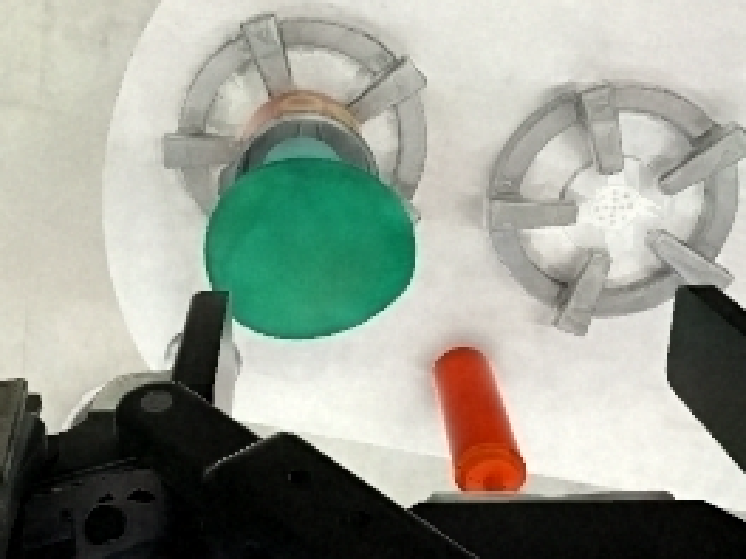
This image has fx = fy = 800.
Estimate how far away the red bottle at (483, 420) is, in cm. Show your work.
Real span ≈ 3.3 cm
Edge pixels: (444, 429), (508, 415)
Span in pixels = √((508 - 444)² + (429 - 415)²) = 66 px
Depth = focal length · real span / span in pixels = 800 · 3.3 / 66 = 40.0 cm
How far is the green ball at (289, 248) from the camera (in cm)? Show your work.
Real span ≈ 6.9 cm
Edge pixels: (204, 248), (418, 248)
Span in pixels = 418 - 204 = 214 px
Depth = focal length · real span / span in pixels = 800 · 6.9 / 214 = 25.8 cm
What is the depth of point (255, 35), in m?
0.387
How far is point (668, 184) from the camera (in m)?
0.409
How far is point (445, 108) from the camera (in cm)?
42.3
